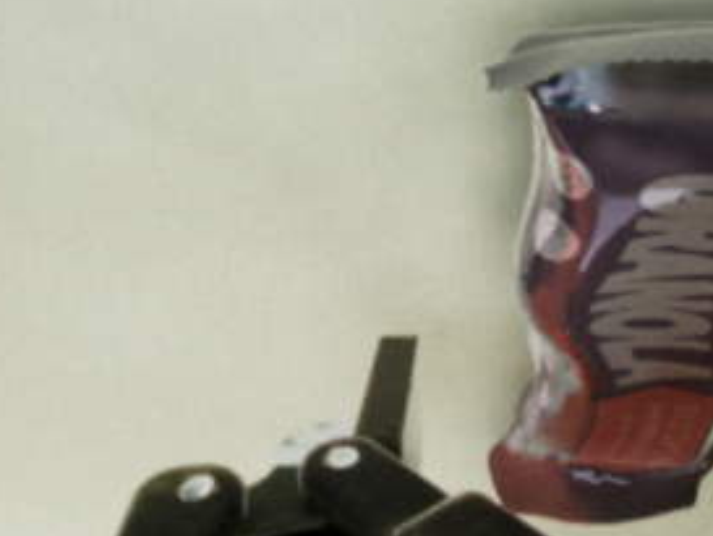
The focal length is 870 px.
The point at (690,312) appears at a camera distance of 14.3 centimetres.
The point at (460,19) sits 12.0 centimetres from the camera.
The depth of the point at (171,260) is 16.9 centimetres.
